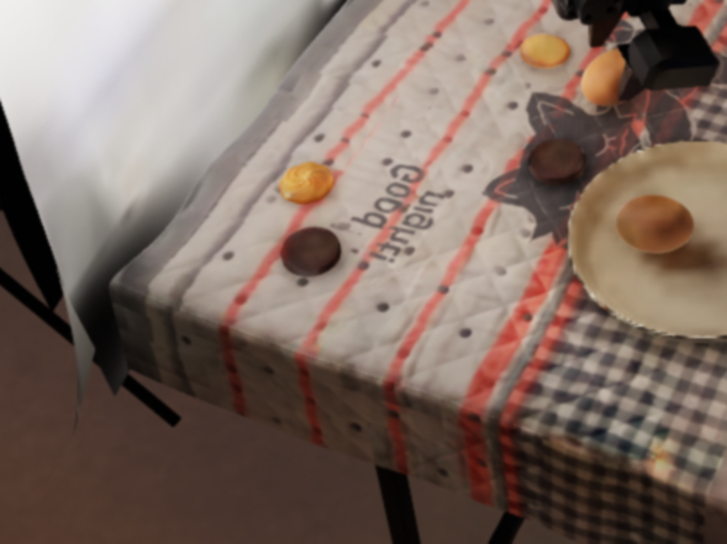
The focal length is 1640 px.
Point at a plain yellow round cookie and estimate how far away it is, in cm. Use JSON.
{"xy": [552, 54], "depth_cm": 139.8}
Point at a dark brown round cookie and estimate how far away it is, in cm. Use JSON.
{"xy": [568, 159], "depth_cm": 130.9}
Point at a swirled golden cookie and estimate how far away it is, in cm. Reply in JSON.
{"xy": [314, 181], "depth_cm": 130.3}
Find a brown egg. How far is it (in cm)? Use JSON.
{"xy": [659, 216], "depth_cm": 121.4}
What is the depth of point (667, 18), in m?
1.277
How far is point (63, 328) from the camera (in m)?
2.008
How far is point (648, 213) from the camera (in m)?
1.215
